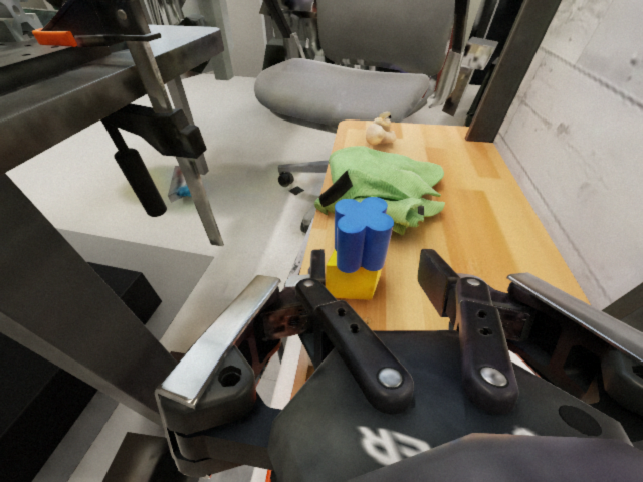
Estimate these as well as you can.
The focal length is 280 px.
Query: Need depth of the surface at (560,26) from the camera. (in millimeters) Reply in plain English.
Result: The depth of the surface at (560,26) is 310 millimeters.
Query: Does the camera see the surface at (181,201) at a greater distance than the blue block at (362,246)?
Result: yep
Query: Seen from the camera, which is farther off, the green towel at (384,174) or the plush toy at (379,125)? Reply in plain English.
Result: Given the green towel at (384,174) and the plush toy at (379,125), the farther one from the lens is the plush toy.
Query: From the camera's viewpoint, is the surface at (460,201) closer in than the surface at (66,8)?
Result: nope
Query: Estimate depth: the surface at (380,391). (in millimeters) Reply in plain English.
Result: From where the picture was taken, the surface at (380,391) is about 67 millimeters away.
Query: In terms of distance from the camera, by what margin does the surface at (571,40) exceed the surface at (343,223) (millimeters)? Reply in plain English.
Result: Compared with the surface at (343,223), the surface at (571,40) is farther from the lens by 109 millimeters.
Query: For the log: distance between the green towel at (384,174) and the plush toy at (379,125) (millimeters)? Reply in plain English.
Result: The distance of the green towel at (384,174) from the plush toy at (379,125) is about 156 millimeters.
